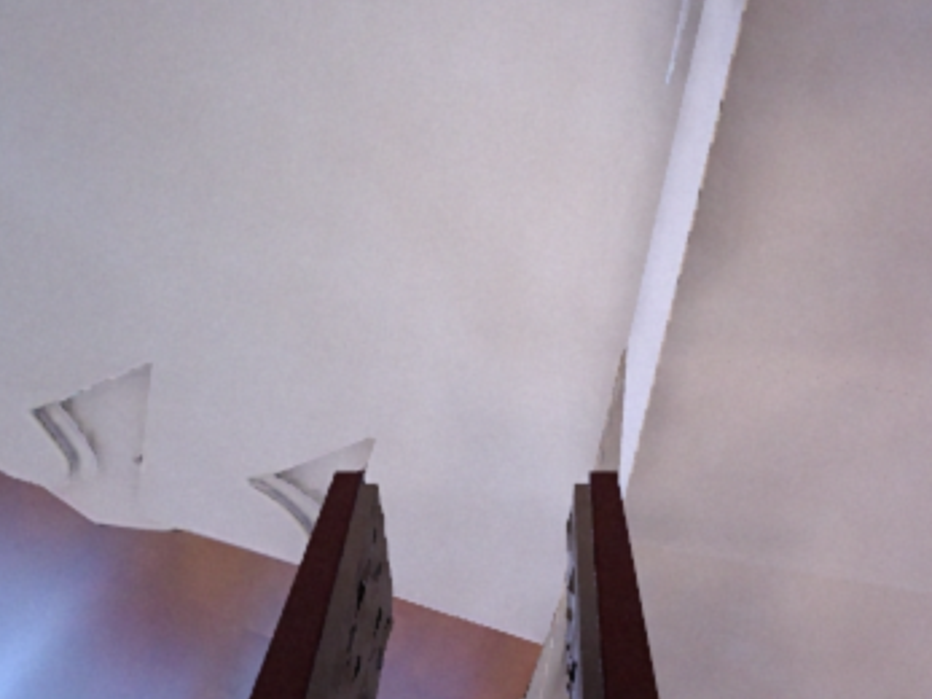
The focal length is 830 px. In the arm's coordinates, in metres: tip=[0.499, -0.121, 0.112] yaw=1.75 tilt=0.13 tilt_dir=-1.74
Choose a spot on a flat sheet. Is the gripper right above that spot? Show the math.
Flat sheet: pixel (108, 498)
Where the gripper would land: (560, 209)
Gap right in the image ~ -0.149 m
Gap up in the image ~ -0.114 m
Image right, in the arm's axes = (cos(yaw), sin(yaw)) = (cos(1.75), sin(1.75)) = (-0.178, 0.984)
Image up, in the arm's axes = (-sin(yaw), cos(yaw)) = (-0.984, -0.178)
Move = gap right * image right + gap up * image up = -0.149 * (-0.178, 0.984) + (-0.114) * (-0.984, -0.178) = (0.139, -0.126) m
New position = tip + move = (0.499, -0.121) + (0.139, -0.126) = (0.638, -0.247) m
Length of the move = sqrt(0.139**2 + (-0.126)**2) = 0.188 m
Lined up (within 0.02 m)? 0.188 >= 0.02, so no
